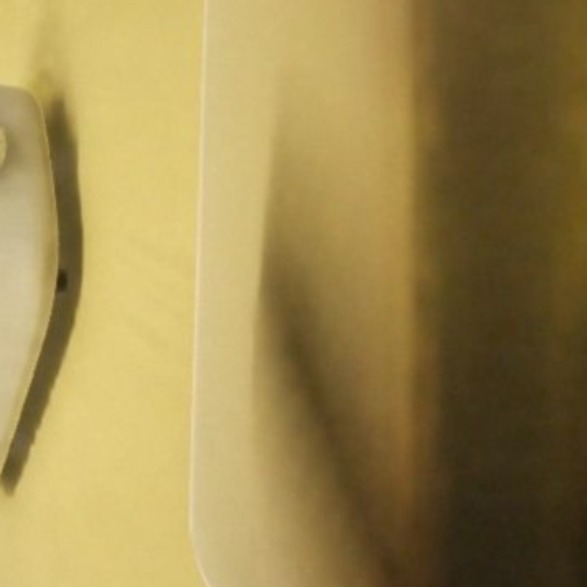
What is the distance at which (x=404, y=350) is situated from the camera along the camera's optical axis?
0.207 ft

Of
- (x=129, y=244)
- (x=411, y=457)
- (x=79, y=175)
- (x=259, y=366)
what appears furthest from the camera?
(x=79, y=175)

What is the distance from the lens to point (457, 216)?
0.211ft

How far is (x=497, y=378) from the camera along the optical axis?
0.211ft

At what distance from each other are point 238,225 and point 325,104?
4.0cm

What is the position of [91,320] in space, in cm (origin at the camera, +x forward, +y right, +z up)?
(36.4, -8.0, -1.1)

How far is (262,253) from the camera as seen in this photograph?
0.335ft

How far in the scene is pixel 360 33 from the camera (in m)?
0.070

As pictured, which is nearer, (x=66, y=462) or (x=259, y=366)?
(x=259, y=366)

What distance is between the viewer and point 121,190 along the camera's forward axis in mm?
331

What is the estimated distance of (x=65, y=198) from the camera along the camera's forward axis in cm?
41.4

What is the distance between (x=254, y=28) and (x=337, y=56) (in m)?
0.037

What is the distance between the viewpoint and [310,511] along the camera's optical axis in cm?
8.0

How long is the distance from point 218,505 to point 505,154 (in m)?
0.075

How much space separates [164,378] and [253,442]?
0.595 ft

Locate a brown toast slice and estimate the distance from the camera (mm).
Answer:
[444,109], 65 mm

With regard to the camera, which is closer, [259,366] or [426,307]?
[426,307]

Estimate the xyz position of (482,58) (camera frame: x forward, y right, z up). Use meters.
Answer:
(0.066, 0.014, 0.017)
